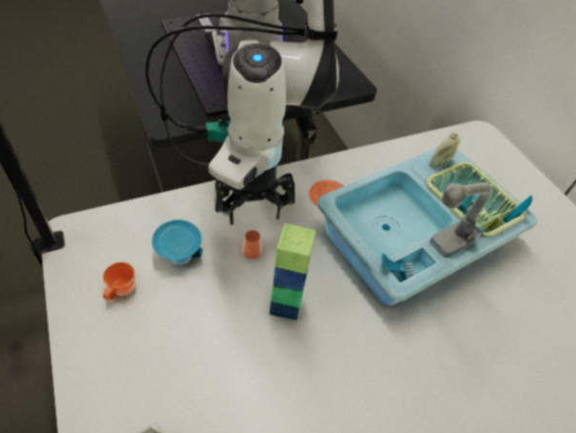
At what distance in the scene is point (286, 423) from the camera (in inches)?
29.01

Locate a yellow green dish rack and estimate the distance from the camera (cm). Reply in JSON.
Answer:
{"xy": [492, 225], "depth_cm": 95.4}

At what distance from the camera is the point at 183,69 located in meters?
1.164

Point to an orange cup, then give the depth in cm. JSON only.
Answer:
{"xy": [254, 242], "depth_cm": 90.3}

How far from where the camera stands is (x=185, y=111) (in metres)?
1.055

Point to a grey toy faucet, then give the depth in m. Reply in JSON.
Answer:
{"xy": [453, 235], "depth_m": 0.880}

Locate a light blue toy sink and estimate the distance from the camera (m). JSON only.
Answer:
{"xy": [389, 190], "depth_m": 1.040}

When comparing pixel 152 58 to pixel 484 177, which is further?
pixel 152 58

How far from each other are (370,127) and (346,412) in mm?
1403

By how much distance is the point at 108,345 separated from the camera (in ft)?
2.602

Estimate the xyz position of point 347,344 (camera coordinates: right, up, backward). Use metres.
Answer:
(0.110, -0.239, -0.836)

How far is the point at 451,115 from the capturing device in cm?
145.7

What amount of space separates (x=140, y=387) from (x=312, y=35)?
63.6 cm

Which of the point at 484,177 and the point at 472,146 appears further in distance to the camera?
the point at 472,146

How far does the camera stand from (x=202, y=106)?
3.482 feet

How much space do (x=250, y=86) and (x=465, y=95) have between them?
988 mm

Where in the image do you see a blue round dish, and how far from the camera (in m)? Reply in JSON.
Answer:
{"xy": [178, 238], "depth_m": 0.900}

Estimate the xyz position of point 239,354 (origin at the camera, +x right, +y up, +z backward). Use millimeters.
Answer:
(-89, -250, -805)

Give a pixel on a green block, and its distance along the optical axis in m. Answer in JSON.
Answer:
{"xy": [288, 249], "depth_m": 0.705}

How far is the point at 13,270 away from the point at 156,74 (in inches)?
38.81

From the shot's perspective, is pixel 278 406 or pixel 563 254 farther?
pixel 563 254

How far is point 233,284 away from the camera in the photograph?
2.943ft

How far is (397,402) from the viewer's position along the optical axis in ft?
2.546
